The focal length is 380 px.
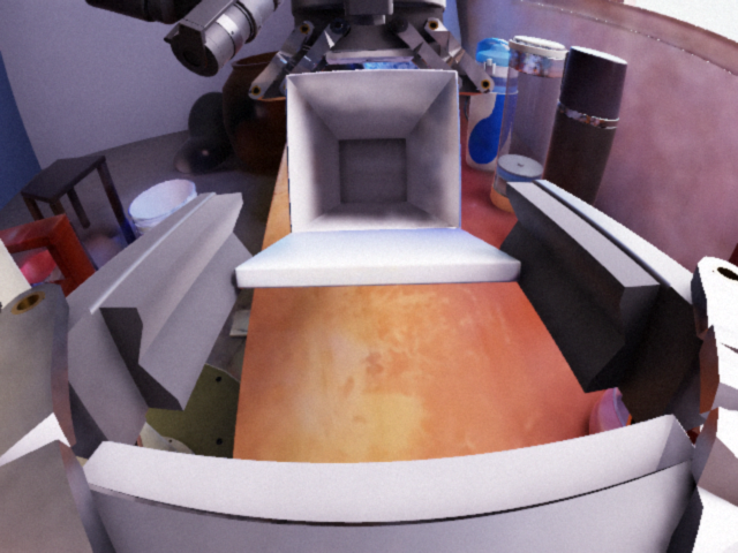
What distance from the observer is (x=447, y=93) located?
0.493ft

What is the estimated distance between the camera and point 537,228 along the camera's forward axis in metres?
0.078

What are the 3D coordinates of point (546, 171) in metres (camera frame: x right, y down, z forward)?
(0.183, -0.109, 0.349)

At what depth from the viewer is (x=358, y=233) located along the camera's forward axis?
0.137 meters

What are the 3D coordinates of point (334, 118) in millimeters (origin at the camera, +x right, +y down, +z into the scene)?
(-23, -106, 236)

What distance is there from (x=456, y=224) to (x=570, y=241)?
9.4 centimetres

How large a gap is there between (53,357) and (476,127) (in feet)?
1.896

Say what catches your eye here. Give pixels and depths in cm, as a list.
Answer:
- black flask (590, 150): 29.5 cm

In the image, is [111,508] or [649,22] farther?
[649,22]

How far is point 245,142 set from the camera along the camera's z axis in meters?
1.838

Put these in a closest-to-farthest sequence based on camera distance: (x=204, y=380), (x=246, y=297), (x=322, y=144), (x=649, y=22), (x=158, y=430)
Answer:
1. (x=322, y=144)
2. (x=649, y=22)
3. (x=158, y=430)
4. (x=204, y=380)
5. (x=246, y=297)

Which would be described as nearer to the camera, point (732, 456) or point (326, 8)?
point (732, 456)

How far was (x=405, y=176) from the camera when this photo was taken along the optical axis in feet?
1.204

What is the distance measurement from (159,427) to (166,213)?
90.6cm

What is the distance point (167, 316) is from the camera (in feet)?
0.200

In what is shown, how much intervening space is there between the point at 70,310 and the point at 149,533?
0.040 m

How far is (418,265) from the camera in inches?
3.32

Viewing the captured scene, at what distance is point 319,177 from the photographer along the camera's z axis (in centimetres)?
22.9
